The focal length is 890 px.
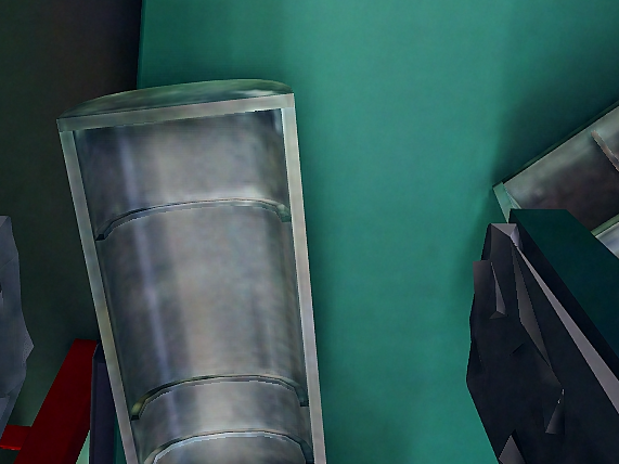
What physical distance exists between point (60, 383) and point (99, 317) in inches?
33.84

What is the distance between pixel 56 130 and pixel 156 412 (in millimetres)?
818

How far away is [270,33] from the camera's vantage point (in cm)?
14.1

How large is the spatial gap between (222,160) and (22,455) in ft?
2.593

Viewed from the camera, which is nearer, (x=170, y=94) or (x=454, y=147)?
(x=170, y=94)

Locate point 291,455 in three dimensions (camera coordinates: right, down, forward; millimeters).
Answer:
(-3, 37, 147)

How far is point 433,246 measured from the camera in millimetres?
158

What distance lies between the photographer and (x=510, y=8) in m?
0.142

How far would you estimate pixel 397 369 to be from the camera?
16.7 cm

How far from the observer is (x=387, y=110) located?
14.7 centimetres

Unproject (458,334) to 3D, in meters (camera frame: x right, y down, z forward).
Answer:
(0.027, 0.019, 0.165)

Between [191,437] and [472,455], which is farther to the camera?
[472,455]

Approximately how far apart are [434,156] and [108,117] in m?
0.059

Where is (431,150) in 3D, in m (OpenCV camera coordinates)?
(0.020, -0.014, 0.151)

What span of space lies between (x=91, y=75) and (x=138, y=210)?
80.3 centimetres

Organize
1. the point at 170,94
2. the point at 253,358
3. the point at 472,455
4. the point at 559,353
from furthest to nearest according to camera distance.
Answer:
the point at 472,455 → the point at 253,358 → the point at 170,94 → the point at 559,353

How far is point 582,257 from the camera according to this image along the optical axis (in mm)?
64

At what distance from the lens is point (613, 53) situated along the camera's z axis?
0.146 metres

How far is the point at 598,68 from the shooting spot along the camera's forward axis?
147 millimetres

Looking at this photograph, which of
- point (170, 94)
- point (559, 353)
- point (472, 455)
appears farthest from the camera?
point (472, 455)

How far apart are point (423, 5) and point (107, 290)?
65mm

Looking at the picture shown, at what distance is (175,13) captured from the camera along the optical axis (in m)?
0.139
